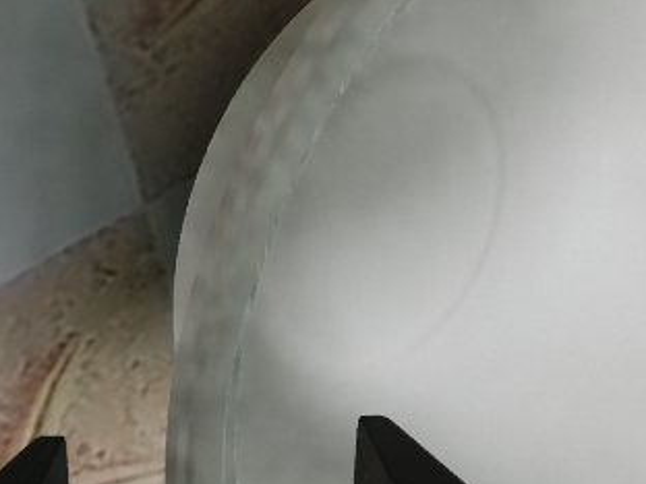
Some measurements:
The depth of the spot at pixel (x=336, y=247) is 6.6 inches.
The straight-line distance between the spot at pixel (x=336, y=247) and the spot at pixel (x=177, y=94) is 1.6 inches.
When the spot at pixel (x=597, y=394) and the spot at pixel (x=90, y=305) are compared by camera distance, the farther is the spot at pixel (x=597, y=394).
